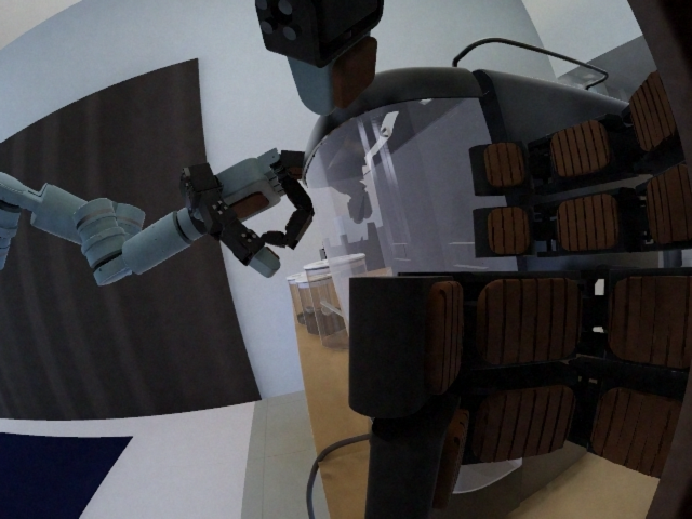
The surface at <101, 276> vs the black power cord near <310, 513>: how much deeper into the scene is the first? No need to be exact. 6 cm
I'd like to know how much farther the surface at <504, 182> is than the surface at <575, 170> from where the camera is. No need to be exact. 2 cm
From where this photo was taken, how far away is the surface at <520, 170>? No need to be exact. 10 cm
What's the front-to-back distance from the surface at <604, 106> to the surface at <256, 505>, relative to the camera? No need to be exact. 86 cm
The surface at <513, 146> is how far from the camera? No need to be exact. 10 cm
